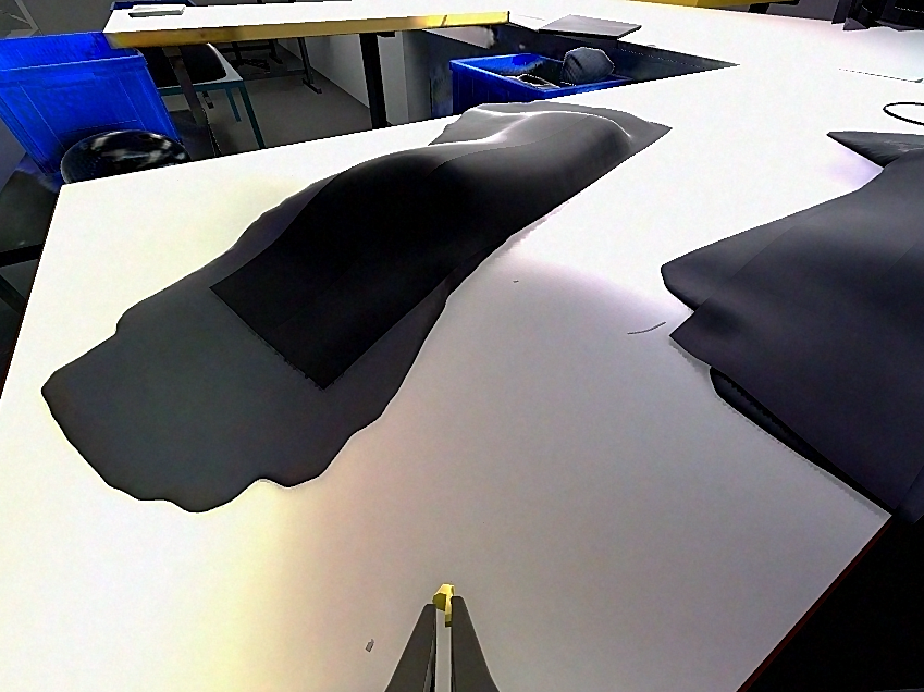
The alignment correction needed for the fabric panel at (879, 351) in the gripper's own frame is 233 millimeters to the right and 52 millimeters up.
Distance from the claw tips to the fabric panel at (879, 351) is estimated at 262 millimeters.
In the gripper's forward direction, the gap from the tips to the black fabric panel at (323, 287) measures 159 millimeters.
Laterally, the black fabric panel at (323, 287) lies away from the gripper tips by 82 millimeters to the left.
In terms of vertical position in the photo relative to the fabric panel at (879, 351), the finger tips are further down.
